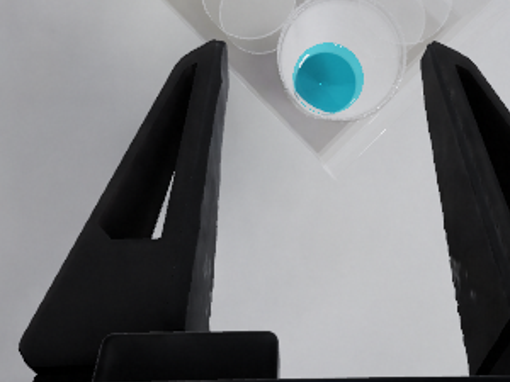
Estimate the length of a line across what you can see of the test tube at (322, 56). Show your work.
True size ~ 3.0 cm
Edge pixels: (275, 56), (405, 56)
Apparent size = 405 - 275 = 130 px
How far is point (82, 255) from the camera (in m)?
0.07
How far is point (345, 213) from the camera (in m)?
0.25
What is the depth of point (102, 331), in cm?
6.5
